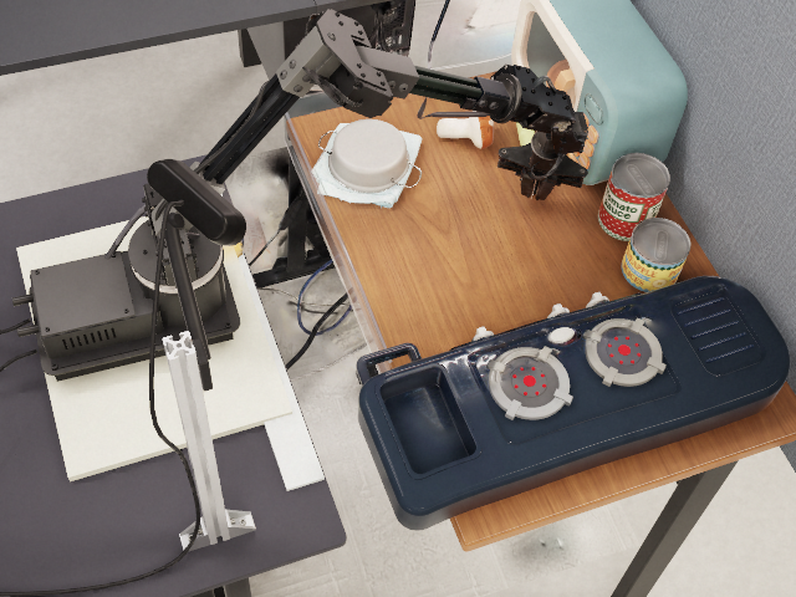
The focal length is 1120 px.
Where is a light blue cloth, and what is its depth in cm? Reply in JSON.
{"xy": [321, 172], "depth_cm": 134.4}
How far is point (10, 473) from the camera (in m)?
1.118
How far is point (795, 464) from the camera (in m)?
1.263
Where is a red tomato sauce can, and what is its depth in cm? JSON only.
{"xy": [617, 212], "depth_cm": 128.3}
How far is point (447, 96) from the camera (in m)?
1.078
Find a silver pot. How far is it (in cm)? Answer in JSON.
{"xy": [379, 161], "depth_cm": 131.4}
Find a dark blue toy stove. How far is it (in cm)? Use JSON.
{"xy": [478, 442], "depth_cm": 110.5}
